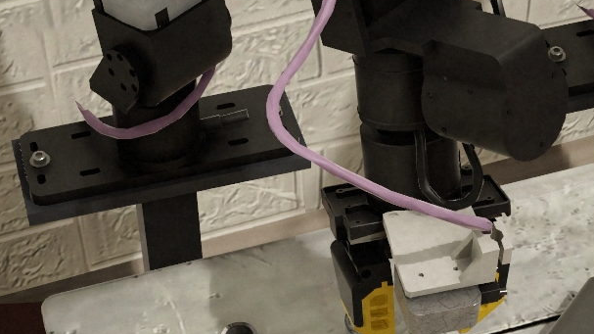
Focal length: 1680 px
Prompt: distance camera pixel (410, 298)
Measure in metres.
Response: 0.931 meters.

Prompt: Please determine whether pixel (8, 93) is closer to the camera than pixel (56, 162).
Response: No.

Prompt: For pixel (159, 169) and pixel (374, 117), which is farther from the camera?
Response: Pixel (159, 169).

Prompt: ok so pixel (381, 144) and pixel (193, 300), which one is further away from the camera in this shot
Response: Pixel (193, 300).

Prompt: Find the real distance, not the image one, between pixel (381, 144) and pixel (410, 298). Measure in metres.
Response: 0.093 meters.

